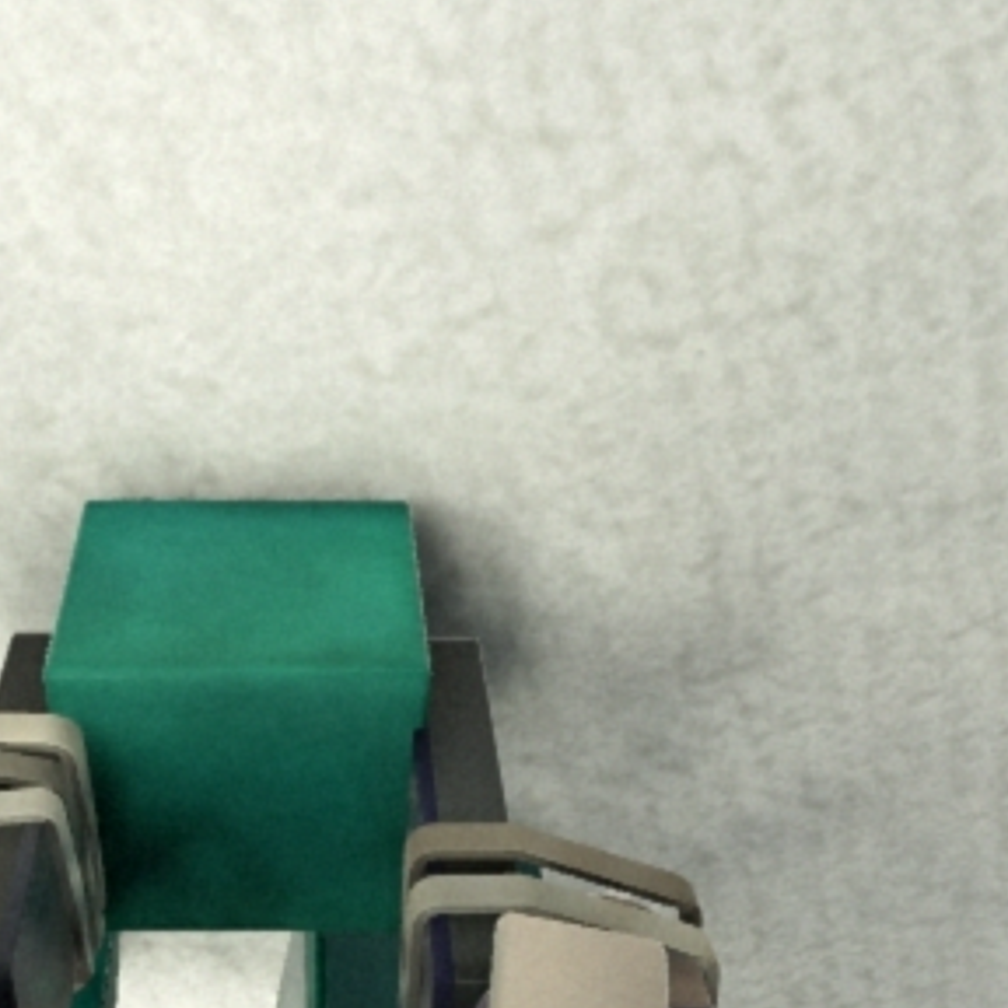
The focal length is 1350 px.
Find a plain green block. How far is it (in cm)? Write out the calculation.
Location: (274, 799)
Endpoints: (236, 501), (236, 930)
Size in pixels = 930 - 501 = 429 px
True size: about 3.9 cm
Depth = focal length * true size / size in pixels = 1350 * 3.9 / 429 = 12.3 cm
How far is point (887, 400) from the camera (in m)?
0.124
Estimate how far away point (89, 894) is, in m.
0.112
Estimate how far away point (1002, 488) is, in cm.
13.0
